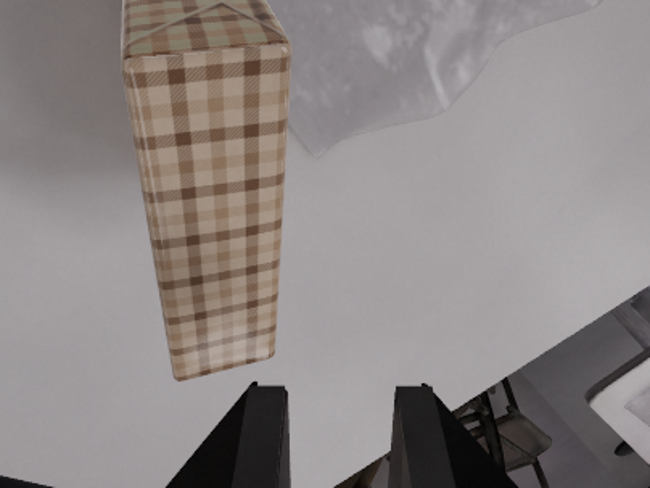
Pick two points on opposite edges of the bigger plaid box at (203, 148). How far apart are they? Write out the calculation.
Actual span ≈ 3.0 cm
Edge pixels: (135, 148), (286, 148)
Span in pixels = 286 - 135 = 151 px
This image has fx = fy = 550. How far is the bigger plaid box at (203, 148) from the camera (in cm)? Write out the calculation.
Distance from the camera = focal length × actual span / span in pixels = 550 × 3.0 / 151 = 10.9 cm
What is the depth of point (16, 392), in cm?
28.9
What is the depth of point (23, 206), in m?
0.225
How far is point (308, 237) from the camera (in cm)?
29.4
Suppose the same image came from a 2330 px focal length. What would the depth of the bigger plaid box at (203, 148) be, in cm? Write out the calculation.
Distance from the camera = focal length × actual span / span in pixels = 2330 × 3.0 / 151 = 46.3 cm
